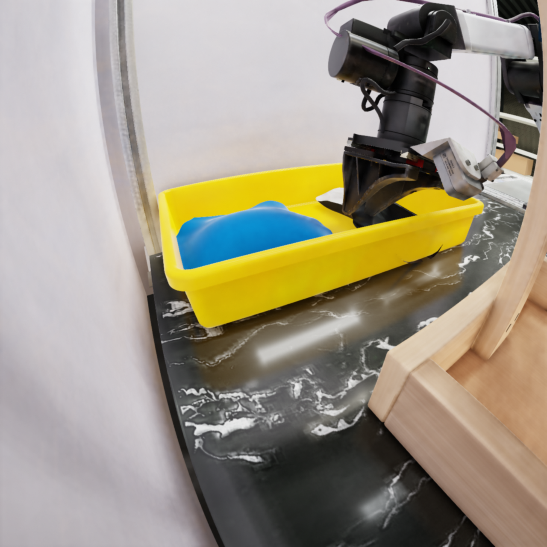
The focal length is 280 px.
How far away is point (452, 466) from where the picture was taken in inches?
3.50

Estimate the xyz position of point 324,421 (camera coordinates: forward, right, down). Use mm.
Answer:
(146, 30, 87)

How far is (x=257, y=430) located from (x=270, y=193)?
34.9 centimetres

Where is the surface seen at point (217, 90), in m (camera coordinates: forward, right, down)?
(0.336, -0.081, -0.265)

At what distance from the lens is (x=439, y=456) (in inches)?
3.82

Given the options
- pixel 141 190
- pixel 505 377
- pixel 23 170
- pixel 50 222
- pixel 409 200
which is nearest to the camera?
pixel 23 170

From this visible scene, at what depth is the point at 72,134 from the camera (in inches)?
5.66

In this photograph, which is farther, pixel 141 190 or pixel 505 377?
pixel 141 190

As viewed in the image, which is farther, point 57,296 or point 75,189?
point 75,189

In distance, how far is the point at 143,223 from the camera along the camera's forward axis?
0.343 m

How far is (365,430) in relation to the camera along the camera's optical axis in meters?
0.138

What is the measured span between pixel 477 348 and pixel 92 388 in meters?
0.238

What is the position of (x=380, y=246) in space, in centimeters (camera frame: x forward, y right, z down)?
(24.0, 9.8, -2.4)

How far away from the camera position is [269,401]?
6.32 inches

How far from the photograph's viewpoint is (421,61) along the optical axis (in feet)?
0.663

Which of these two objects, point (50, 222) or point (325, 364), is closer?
point (50, 222)

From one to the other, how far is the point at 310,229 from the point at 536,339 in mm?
245

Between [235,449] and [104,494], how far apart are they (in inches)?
3.32

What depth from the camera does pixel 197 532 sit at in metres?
0.125

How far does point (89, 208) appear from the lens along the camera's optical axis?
17.7 cm

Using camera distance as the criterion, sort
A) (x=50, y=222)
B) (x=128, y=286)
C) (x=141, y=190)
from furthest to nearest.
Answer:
(x=141, y=190) → (x=128, y=286) → (x=50, y=222)

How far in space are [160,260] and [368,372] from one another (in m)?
0.264

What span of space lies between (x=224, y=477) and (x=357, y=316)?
15.7 cm
